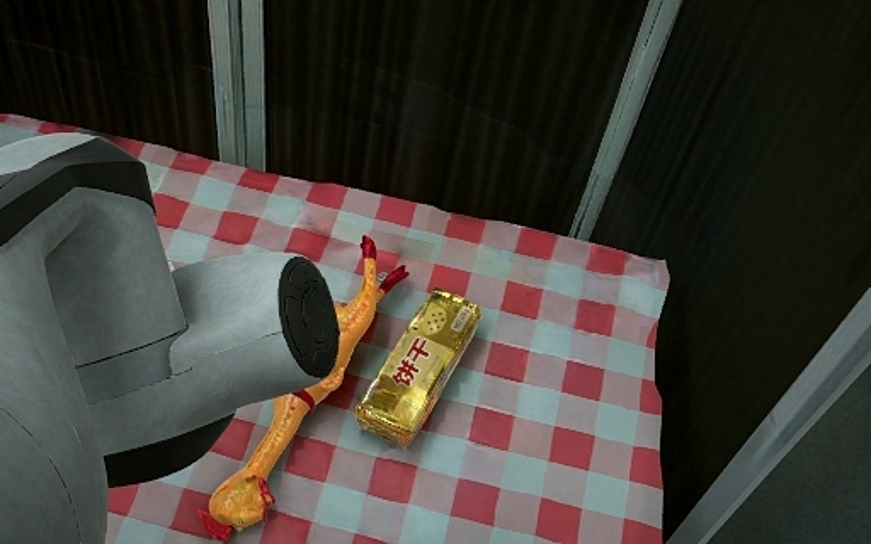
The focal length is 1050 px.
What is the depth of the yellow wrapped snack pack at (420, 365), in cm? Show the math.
Physical size ≈ 16.6 cm
Endpoints: (377, 435), (463, 297)
Apparent size = √((463 - 377)² + (435 - 297)²) = 163 px
Depth = focal length × physical size / apparent size = 1050 × 16.6 / 163 = 106.9 cm
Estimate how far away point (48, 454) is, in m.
0.294
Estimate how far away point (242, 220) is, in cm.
115.5
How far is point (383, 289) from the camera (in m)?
1.096
